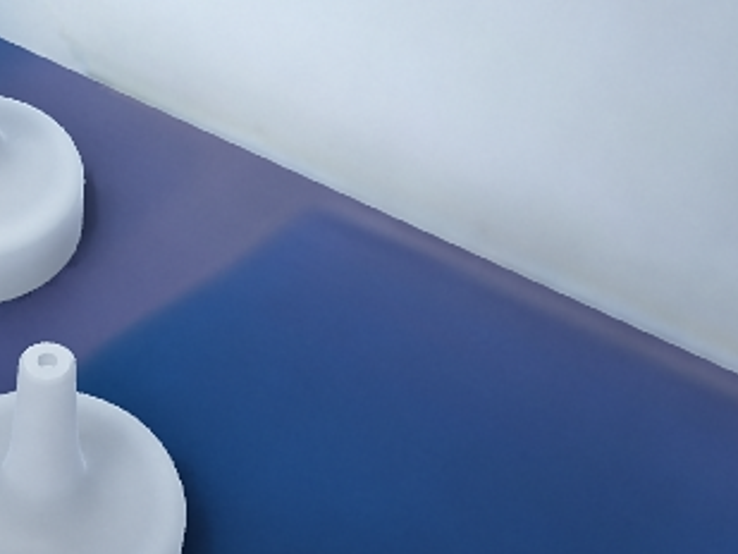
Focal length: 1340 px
Out of the surface at [80, 380] and the surface at [5, 438], which one is the farther away?
=> the surface at [80, 380]
how far away is the surface at [127, 376] from the white nozzle @ [41, 485]
(in inches)
=> 1.5 in
Please give distance of the surface at [244, 526] from the surface at [369, 493]. (in inches)
=> 0.7 in
Tell me the distance from the camera to the white nozzle @ [41, 485]. (in inches)
=> 5.4 in
Is the surface at [244, 526] or is the surface at [478, 275] the farther one from the camera?
=> the surface at [478, 275]
Now determine: the surface at [41, 550] or the surface at [369, 493], which is farther from the camera?
=> the surface at [369, 493]
